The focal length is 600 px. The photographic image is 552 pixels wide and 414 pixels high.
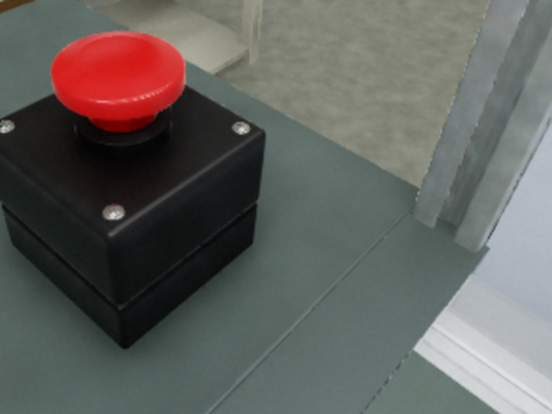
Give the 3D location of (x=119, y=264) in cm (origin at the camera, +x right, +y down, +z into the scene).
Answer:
(-4.4, 1.6, 16.7)

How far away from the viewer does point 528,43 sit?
0.200 m

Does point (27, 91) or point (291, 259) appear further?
point (27, 91)

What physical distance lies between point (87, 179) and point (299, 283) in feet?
0.304

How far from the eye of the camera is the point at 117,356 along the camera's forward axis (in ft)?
0.649

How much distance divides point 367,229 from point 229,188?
0.257ft

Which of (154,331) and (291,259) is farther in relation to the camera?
(291,259)

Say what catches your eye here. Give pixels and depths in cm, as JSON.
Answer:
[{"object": "stop button", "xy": [122, 199], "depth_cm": 16.8}]

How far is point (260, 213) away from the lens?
251 mm

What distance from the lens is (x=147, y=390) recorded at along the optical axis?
0.627ft

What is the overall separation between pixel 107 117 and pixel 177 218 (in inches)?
1.47

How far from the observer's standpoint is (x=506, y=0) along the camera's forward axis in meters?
0.188

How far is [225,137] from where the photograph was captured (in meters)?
0.192

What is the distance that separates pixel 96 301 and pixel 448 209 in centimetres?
14.8

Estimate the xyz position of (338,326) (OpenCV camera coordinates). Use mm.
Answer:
(22, 42, 217)

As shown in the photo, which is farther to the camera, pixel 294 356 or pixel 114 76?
pixel 294 356

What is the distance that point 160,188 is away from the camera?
0.172 m

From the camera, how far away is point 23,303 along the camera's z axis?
207 mm
